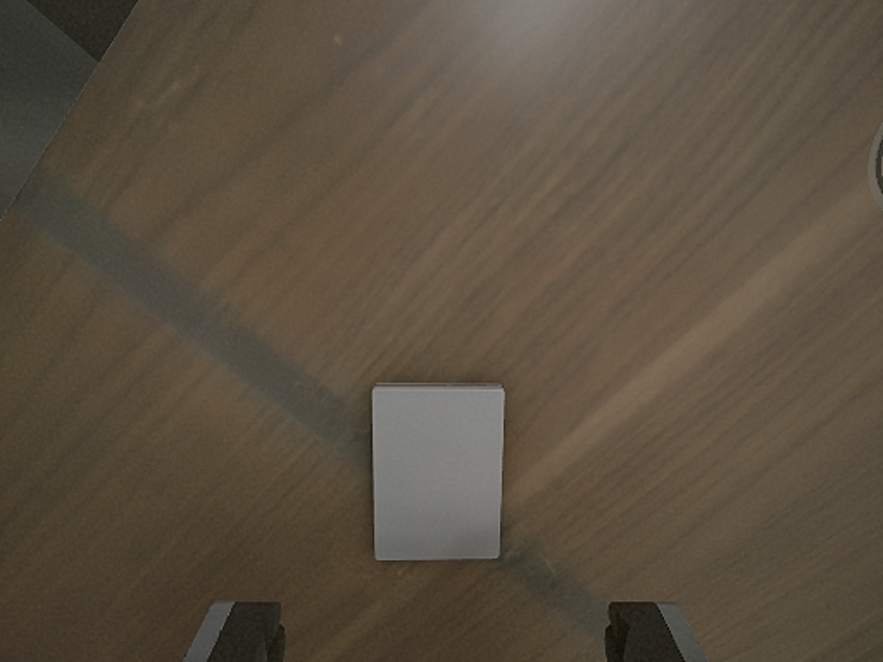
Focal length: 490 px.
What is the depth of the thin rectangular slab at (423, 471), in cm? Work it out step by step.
Actual size ~ 5.3 cm
Edges: (372, 471), (501, 471)
Apparent size = 501 - 372 = 129 px
Distance from the camera = focal length * actual size / apparent size = 490 * 5.3 / 129 = 20.1 cm
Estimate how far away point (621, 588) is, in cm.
22.9
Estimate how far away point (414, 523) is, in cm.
20.9
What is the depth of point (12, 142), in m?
0.567
